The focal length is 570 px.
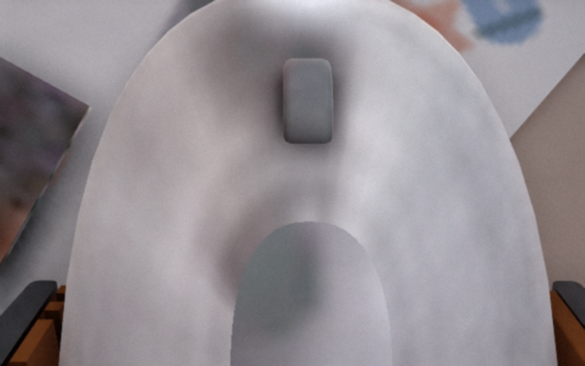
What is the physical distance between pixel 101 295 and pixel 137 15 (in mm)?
98

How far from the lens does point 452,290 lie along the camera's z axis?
6.1 centimetres

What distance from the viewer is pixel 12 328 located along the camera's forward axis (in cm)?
7.2

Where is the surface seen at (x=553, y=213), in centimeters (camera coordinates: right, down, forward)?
(6.1, 0.7, 13.3)

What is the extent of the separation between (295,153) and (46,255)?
0.085 meters

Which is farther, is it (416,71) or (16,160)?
(16,160)

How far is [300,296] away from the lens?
0.061 meters

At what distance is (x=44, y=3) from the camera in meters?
0.144

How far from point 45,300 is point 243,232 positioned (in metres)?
0.034

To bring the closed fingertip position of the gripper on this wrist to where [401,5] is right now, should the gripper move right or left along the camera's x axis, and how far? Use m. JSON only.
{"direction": "right", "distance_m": 0.026}

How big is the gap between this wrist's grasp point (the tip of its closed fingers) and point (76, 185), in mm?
74

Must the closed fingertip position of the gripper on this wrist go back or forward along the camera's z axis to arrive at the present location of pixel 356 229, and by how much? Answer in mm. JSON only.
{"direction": "back", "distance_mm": 21}

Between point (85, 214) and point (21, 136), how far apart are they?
5.2 cm

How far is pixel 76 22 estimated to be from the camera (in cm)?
14.3

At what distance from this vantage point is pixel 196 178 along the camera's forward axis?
6.6cm

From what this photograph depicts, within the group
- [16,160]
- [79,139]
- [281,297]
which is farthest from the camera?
[79,139]

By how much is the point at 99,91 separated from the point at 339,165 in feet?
0.297

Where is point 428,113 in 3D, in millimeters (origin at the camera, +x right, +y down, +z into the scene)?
(17, -9, 73)

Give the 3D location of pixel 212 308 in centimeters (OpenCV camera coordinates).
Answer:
(-0.8, 1.3, 6.0)

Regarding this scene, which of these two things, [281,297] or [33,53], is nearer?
[281,297]

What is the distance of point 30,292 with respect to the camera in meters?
0.080

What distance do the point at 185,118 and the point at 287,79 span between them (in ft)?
0.046

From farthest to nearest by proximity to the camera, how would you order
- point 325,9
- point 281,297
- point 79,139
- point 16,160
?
point 79,139
point 16,160
point 325,9
point 281,297

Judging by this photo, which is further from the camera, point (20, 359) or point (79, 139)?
point (79, 139)

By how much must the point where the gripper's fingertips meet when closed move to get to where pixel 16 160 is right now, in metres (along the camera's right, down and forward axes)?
(-0.057, -0.026, 0.029)

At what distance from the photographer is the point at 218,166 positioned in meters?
0.067

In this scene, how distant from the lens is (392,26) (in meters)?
0.086
